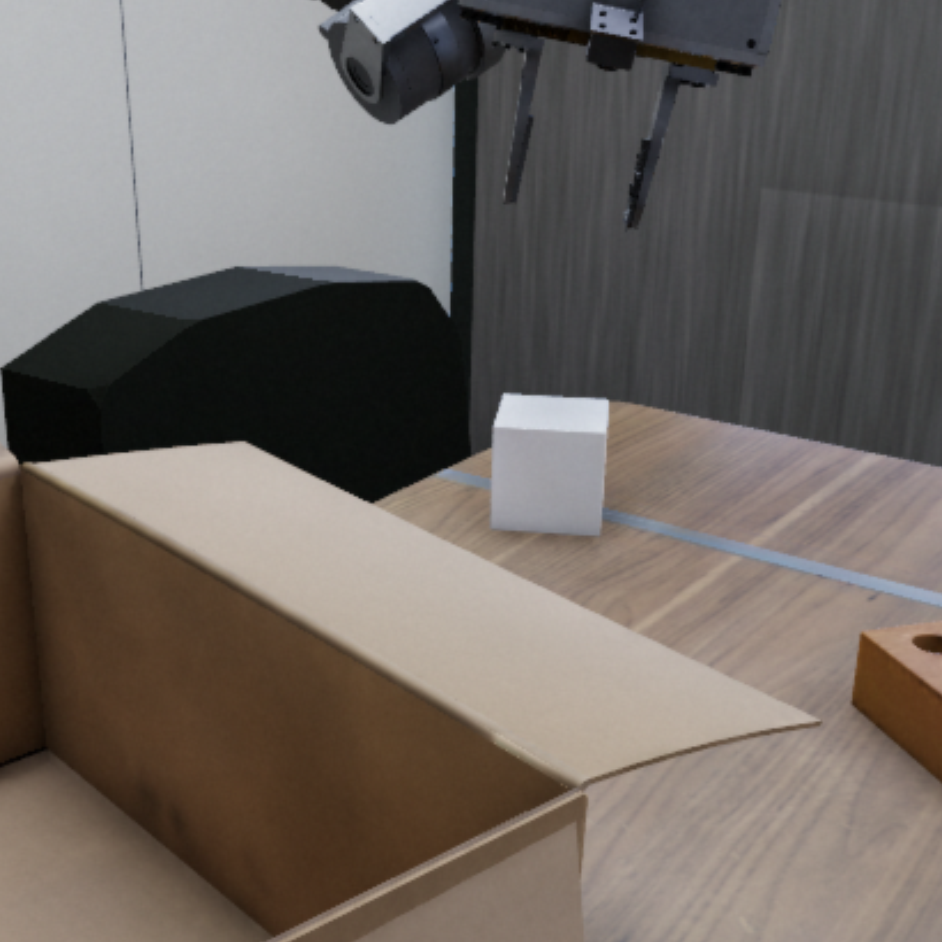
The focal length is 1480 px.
Input: Set the gripper width for the white cube at 529,442: how wide is it?
[a] 10 centimetres
[b] 4 centimetres
[c] 7 centimetres
Output: c
